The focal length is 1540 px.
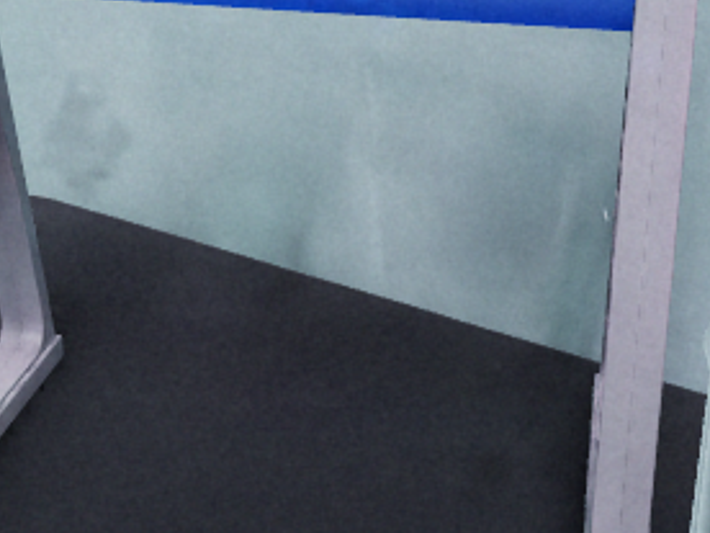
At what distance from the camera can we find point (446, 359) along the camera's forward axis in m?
0.752

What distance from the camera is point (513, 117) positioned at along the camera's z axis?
0.742m

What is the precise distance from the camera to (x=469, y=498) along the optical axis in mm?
638

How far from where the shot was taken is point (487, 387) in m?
0.726

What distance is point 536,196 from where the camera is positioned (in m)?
0.750

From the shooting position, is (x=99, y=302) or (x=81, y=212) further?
(x=81, y=212)

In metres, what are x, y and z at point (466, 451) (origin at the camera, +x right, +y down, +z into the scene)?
(0.049, 0.081, 0.672)

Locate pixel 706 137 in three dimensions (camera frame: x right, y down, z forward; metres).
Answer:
(0.156, -0.057, 0.686)

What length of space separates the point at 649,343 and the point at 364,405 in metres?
0.195

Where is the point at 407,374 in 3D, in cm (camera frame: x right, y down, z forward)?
(2.5, 5.2, 73.7)

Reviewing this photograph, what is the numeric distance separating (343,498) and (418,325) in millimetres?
167

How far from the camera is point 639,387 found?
549mm

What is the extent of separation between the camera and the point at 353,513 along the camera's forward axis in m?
0.627

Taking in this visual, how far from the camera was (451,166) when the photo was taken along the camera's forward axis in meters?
0.773

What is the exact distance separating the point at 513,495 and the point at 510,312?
6.34 inches

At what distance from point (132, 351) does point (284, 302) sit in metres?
0.092

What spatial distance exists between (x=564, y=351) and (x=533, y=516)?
0.151 metres

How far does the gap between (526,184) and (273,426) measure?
0.174 metres

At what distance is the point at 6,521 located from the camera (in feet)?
2.032
